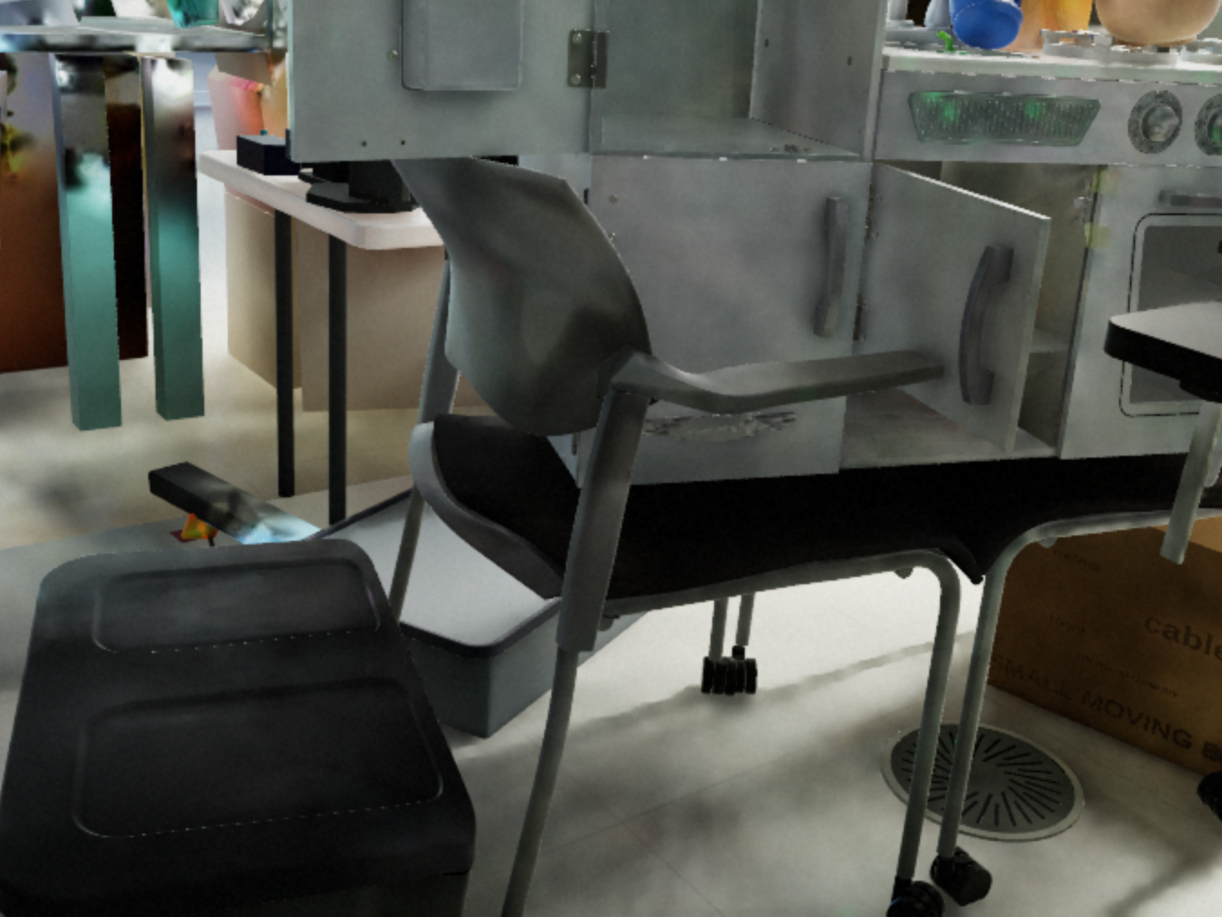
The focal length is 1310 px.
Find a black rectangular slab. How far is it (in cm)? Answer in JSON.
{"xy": [163, 666], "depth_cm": 120.2}
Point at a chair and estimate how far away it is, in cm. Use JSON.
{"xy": [572, 359], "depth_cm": 107.0}
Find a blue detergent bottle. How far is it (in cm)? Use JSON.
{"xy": [984, 13], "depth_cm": 129.5}
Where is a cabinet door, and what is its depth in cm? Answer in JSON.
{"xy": [933, 290], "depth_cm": 107.6}
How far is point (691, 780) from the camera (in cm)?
159.3
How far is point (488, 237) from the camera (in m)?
1.068
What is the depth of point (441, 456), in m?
1.299
